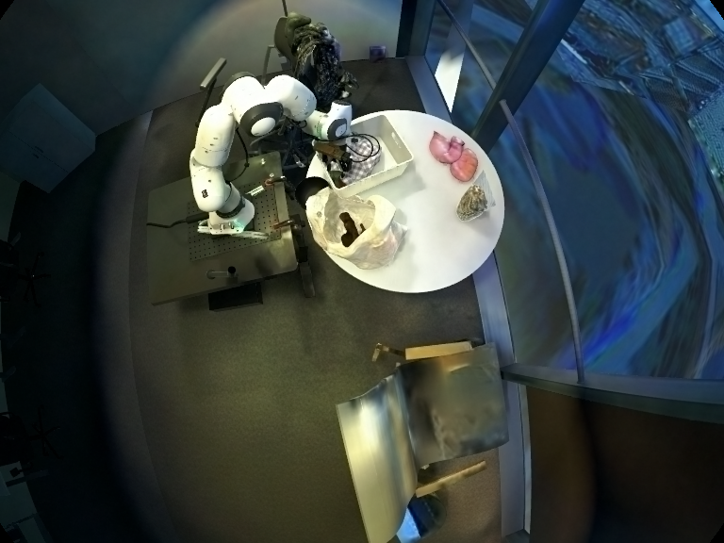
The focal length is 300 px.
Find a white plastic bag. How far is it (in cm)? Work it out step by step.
Position in the image: (383, 235)
Edge pixels: (307, 200), (398, 246)
Apparent span = √((398 − 307)² + (246 − 200)²) = 102 px
True span ≈ 40.1 cm
Distance = focal length × true span ÷ apparent span = 300 × 40.1 ÷ 102 = 117.9 cm
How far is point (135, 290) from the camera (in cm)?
202.6
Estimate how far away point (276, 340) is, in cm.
197.4
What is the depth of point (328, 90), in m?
1.443
